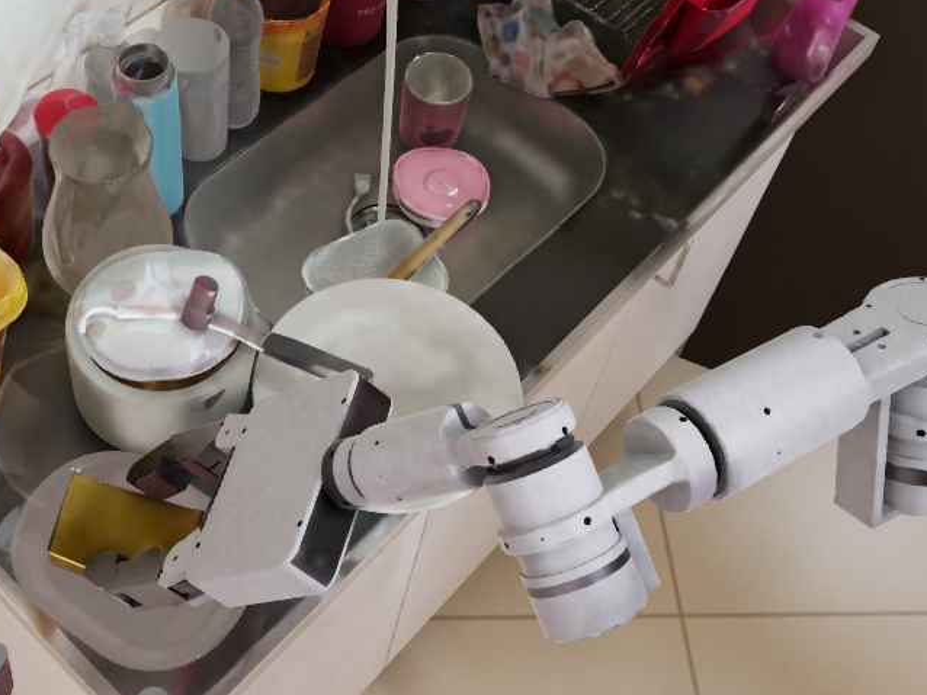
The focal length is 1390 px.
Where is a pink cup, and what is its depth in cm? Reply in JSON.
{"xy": [435, 77], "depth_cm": 168.6}
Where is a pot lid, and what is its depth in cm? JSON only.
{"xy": [125, 345], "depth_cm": 121.7}
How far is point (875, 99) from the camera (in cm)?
183.5
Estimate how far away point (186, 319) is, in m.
1.221
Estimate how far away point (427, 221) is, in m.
1.603
